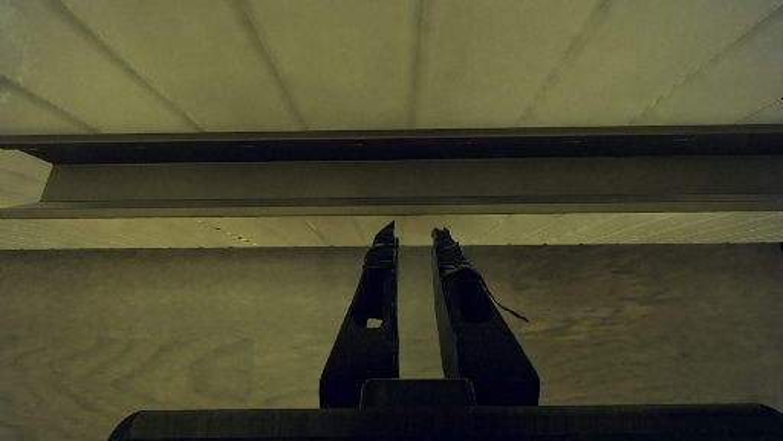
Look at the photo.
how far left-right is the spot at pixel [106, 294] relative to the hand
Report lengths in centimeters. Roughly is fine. left: 36
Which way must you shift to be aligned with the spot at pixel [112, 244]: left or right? left
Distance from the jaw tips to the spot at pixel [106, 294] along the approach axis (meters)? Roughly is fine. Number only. 0.13
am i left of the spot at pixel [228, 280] no
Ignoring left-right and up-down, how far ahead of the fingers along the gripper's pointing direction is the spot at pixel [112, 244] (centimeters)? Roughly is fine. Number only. 6
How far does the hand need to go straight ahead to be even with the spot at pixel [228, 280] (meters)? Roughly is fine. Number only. 0.14
